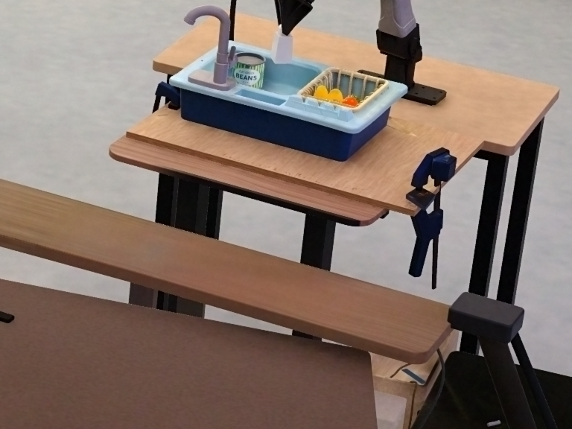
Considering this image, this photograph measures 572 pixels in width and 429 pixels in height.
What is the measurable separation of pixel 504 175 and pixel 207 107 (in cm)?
68.0

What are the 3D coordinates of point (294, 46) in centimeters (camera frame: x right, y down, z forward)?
(1.9, -36.6, 490.4)

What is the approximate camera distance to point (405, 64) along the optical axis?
4678 mm

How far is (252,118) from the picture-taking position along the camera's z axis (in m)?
4.280

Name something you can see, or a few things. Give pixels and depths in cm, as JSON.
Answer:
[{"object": "salt shaker", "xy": [280, 56], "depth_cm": 435.5}, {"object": "yellow dish rack", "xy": [377, 91], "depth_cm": 433.6}, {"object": "blue clamp", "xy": [431, 166], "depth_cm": 413.3}, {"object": "gray faucet spout", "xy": [209, 9], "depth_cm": 422.6}]

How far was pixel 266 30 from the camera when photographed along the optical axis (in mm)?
4978

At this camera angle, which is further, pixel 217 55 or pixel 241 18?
pixel 241 18

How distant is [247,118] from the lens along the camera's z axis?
4.287 metres

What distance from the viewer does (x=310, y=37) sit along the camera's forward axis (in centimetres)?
496.4

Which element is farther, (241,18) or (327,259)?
(241,18)

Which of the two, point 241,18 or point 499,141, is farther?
point 241,18

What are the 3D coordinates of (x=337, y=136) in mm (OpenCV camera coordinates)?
(96, -146, 4219)

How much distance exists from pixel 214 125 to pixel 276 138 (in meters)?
0.132

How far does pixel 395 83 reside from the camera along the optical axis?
440.8cm

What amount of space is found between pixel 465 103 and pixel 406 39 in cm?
19.8

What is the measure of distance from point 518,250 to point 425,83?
456 millimetres

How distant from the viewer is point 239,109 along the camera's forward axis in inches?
168.65

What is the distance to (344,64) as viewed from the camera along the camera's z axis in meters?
4.837
